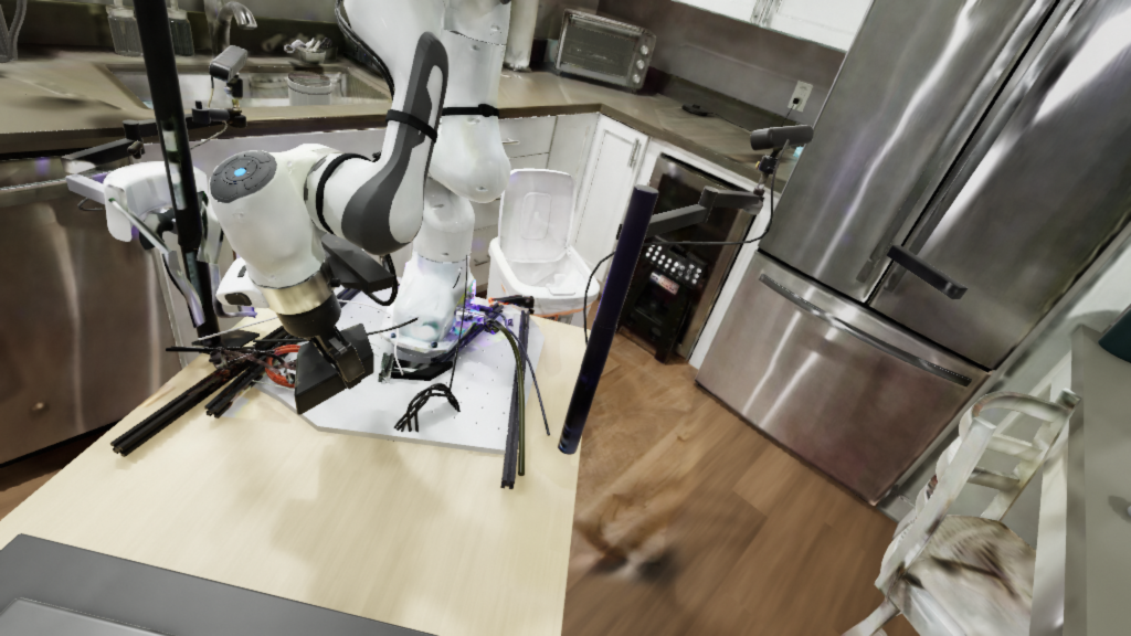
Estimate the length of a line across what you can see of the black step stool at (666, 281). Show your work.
Real span ≈ 48.5 cm
Edge pixels: (640, 341), (681, 247)
Span in the image = √((681 − 640)² + (341 − 247)²) = 103 px
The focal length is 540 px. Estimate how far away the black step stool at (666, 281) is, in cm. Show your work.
Depth = focal length × real span ÷ span in the image = 540 × 48.5 ÷ 103 = 254.3 cm
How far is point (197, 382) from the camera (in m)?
0.906
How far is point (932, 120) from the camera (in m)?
1.545
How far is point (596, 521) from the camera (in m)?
1.727
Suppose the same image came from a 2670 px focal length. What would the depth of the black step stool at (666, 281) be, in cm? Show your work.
Depth = focal length × real span ÷ span in the image = 2670 × 48.5 ÷ 103 = 1257.2 cm
